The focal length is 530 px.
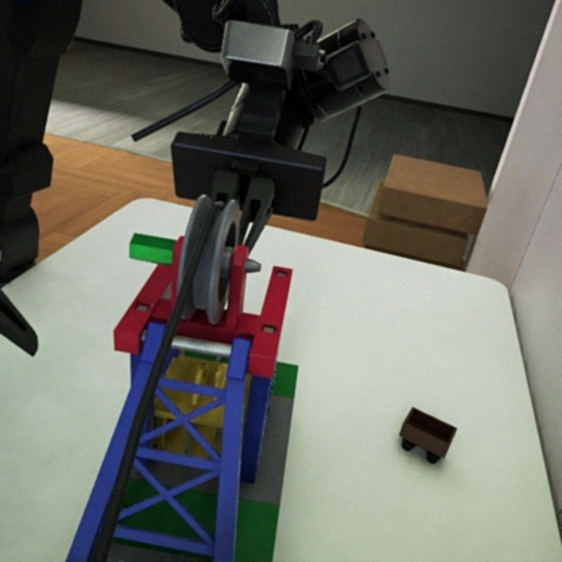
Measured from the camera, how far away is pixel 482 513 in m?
0.43

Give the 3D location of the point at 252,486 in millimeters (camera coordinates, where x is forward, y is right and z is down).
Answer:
(361, -19, 139)

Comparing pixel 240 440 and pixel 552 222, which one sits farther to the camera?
pixel 552 222

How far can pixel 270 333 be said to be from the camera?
30.0 cm

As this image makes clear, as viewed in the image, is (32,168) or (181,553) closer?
(181,553)

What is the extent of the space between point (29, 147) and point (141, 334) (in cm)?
36.8

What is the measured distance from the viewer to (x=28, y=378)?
49.3 cm

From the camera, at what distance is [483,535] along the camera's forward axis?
0.41 metres

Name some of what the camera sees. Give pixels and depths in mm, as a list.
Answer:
- tub [425, 430]: 478 mm
- carton [425, 190]: 1558 mm
- backstay [235, 380]: 284 mm
- green hexagonal prism [152, 248]: 284 mm

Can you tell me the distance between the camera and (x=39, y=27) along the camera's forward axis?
473 mm

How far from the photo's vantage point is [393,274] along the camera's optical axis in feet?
2.51

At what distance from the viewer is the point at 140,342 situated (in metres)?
0.29

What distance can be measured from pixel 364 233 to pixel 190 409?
4.324 feet

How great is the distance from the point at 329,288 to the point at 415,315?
116mm

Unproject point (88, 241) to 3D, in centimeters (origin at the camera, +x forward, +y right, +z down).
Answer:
(73.1, -26.4, -5.4)

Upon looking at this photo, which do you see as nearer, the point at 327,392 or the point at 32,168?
the point at 327,392

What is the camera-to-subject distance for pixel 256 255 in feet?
2.50

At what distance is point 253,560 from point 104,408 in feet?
0.71
